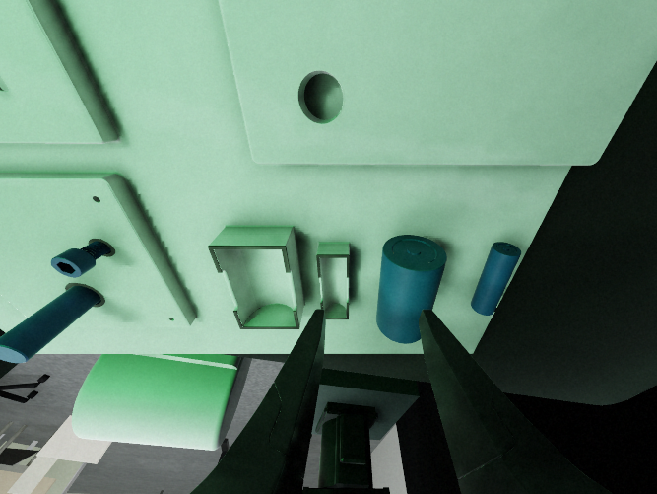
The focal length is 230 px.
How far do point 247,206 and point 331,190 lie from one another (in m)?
0.05

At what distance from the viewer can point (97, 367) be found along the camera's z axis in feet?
1.07

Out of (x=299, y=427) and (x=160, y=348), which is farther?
(x=160, y=348)

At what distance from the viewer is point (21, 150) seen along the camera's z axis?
0.12 m

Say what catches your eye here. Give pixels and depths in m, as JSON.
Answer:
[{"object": "thin blue cylinder", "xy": [493, 289], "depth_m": 0.132}, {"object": "small blue bolt", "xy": [74, 267], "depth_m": 0.124}, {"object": "blue peg", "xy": [42, 330], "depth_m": 0.138}, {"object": "thick blue cylinder", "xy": [411, 274], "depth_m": 0.106}]

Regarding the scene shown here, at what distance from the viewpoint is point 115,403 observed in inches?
12.55

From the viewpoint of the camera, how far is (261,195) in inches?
4.90

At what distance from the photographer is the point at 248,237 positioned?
0.13 m

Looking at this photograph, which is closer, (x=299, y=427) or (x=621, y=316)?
(x=299, y=427)

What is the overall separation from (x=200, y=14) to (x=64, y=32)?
0.05m

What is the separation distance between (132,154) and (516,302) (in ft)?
0.84

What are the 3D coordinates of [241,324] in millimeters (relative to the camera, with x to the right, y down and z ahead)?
(-54, 49, 155)

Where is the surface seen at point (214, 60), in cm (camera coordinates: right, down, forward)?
(-4.4, -7.4, 9.3)

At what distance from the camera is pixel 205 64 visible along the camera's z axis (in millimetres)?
94

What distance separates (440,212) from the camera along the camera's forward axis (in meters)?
0.12

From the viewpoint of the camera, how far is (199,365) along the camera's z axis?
1.140 ft

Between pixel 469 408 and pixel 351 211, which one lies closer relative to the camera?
pixel 469 408

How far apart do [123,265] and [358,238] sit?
13.9 cm
